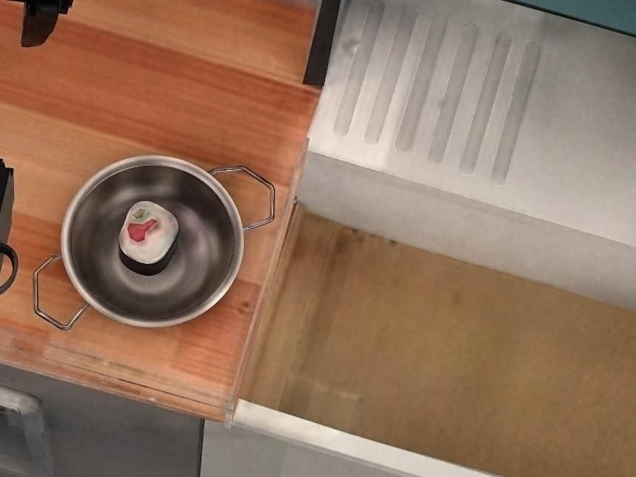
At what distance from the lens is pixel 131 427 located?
4.106 feet

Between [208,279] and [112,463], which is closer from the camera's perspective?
[208,279]

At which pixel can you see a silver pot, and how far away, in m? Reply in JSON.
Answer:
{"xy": [96, 255], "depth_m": 1.191}

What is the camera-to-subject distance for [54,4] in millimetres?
1118

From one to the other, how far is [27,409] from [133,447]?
0.261ft

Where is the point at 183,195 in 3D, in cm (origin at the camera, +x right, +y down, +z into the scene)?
(-7.2, -2.3, 120.0)

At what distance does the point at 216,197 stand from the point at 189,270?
0.043m

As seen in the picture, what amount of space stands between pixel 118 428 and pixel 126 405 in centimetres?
5.4

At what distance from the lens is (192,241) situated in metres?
1.200

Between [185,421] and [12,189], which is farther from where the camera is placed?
[185,421]

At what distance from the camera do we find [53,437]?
1320mm

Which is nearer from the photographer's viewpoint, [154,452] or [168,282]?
[168,282]

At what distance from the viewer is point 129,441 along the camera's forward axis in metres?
1.282

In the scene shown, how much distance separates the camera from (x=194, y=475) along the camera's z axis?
1.315 metres

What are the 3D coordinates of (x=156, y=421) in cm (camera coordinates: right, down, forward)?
(-8.8, 10.0, 122.6)

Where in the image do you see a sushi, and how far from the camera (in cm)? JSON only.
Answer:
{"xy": [136, 241], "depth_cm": 117.4}

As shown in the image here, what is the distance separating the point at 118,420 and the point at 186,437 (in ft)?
0.131

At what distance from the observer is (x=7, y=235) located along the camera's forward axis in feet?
2.641

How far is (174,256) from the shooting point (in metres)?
1.197
